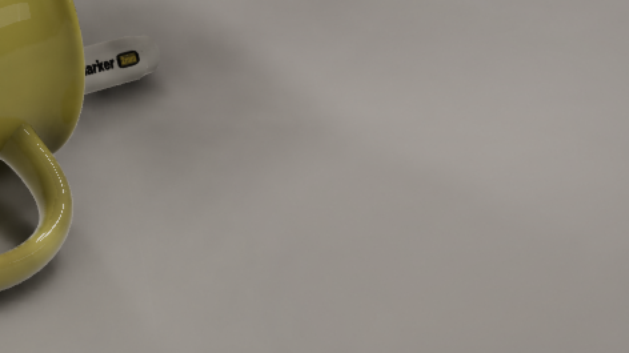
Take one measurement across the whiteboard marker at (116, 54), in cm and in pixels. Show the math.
Physical span ≈ 1.4 cm
Edges: (113, 39), (124, 82)
Span in pixels = sqrt((124 - 113)^2 + (82 - 39)^2) = 44 px
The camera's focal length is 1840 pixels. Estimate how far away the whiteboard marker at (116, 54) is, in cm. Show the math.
Depth = focal length * physical span / span in pixels = 1840 * 1.4 / 44 = 58.5 cm
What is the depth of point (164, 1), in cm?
65.8
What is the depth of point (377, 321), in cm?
49.7
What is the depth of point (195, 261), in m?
0.516
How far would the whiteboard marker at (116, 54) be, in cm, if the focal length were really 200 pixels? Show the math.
Depth = focal length * physical span / span in pixels = 200 * 1.4 / 44 = 6.4 cm
